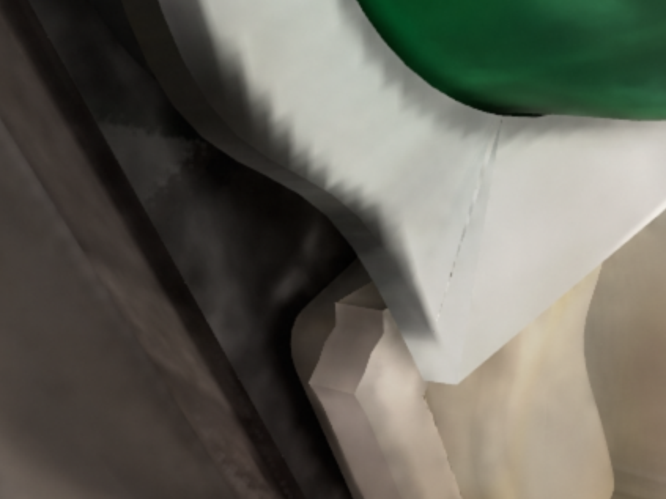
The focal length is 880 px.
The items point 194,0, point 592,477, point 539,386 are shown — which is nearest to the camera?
point 194,0

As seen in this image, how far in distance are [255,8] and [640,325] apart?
0.466 feet

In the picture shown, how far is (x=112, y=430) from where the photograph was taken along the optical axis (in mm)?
181

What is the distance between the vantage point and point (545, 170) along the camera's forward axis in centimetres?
11.6

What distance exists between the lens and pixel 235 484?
17.7 centimetres

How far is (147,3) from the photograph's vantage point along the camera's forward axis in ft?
0.282

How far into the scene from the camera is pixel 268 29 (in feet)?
0.295

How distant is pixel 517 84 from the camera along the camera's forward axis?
0.102m

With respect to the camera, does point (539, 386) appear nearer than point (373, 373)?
No

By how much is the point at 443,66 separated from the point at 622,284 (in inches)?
4.39

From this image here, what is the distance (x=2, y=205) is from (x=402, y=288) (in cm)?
7.2

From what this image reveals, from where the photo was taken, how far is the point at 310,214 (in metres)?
0.162

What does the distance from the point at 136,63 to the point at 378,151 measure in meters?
0.046

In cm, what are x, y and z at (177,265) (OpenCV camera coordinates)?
(-2.5, 0.3, 14.0)

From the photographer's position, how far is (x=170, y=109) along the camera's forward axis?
0.137 meters

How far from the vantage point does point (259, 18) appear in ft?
0.292

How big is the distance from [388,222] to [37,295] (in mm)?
78

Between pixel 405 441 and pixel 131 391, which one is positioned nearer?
pixel 405 441

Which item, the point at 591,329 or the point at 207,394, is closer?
the point at 207,394

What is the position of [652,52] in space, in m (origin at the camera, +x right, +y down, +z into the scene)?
(0.034, -0.021, 0.093)

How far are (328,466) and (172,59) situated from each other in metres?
0.107

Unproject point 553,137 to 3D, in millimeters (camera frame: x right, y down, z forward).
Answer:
(29, -15, 116)

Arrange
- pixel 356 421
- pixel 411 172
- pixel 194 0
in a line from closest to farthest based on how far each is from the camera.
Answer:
pixel 194 0, pixel 411 172, pixel 356 421
